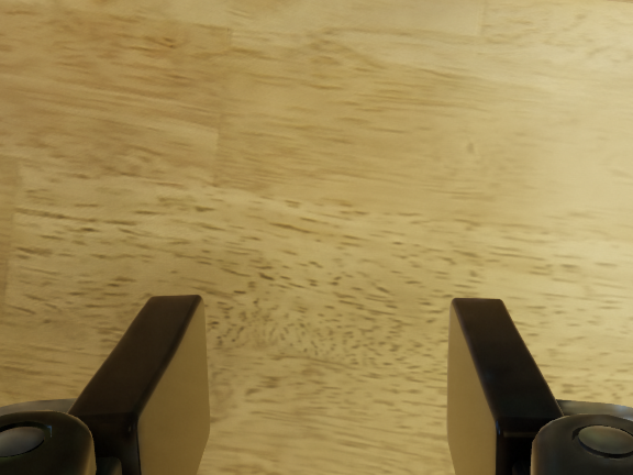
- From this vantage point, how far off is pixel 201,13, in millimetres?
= 326
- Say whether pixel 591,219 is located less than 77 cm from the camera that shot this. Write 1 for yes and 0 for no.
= 1
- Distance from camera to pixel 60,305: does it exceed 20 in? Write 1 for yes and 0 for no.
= 0
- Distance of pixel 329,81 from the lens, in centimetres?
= 32.1
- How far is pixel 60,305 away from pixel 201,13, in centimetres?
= 13.3
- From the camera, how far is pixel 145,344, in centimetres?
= 9.2
